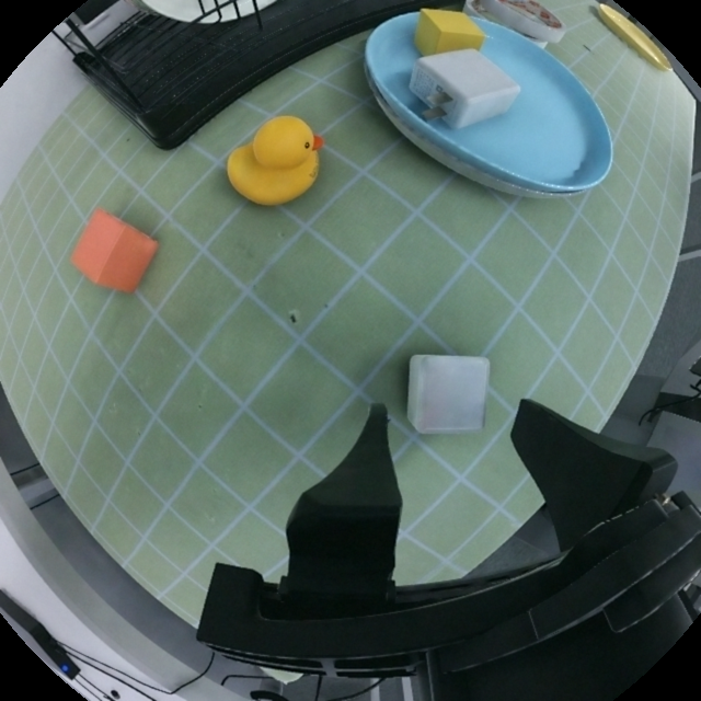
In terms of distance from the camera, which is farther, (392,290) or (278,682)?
(278,682)

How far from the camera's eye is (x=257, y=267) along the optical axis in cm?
15.2

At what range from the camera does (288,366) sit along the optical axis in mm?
153

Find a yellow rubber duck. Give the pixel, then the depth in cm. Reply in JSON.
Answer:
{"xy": [287, 161], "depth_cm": 12.1}

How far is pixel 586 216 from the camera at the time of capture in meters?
0.15

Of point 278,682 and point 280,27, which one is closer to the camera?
point 280,27

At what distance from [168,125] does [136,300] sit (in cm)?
11.6

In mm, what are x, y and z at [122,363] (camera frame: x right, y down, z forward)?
(-144, 8, 153)

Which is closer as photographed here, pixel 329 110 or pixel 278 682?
pixel 329 110

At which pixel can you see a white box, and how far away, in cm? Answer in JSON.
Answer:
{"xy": [479, 95], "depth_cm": 10.9}

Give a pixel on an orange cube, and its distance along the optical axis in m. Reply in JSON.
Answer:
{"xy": [110, 255], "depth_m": 0.118}

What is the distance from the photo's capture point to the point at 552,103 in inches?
5.41

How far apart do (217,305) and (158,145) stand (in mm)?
131

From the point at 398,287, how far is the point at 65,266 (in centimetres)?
24.8

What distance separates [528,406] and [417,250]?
0.10m

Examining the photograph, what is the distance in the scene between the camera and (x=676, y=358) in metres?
0.86

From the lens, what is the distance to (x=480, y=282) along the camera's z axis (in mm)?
152

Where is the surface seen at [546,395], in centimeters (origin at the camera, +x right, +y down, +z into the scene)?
(11.7, 2.7, 15.3)

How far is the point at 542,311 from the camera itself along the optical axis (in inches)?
5.99

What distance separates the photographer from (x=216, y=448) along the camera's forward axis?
6.02 inches

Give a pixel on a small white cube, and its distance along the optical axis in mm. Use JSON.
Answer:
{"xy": [454, 381], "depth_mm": 123}
